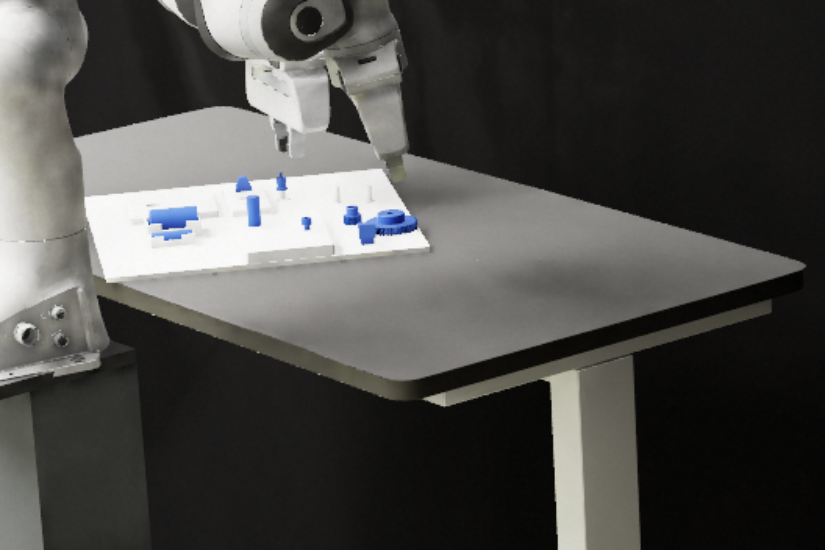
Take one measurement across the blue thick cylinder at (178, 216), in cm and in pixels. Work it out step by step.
True size ≈ 6.2 cm
Edge pixels: (147, 220), (198, 215)
Apparent size = √((198 - 147)² + (220 - 215)²) = 51 px
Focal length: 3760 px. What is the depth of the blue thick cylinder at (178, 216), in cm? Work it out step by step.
Distance from the camera = focal length × true size / apparent size = 3760 × 6.2 / 51 = 457.1 cm
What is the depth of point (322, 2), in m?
4.102
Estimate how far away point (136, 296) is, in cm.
438.5
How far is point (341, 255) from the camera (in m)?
4.432
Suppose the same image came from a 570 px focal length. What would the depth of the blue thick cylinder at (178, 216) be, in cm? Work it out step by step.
Distance from the camera = focal length × true size / apparent size = 570 × 6.2 / 51 = 69.3 cm
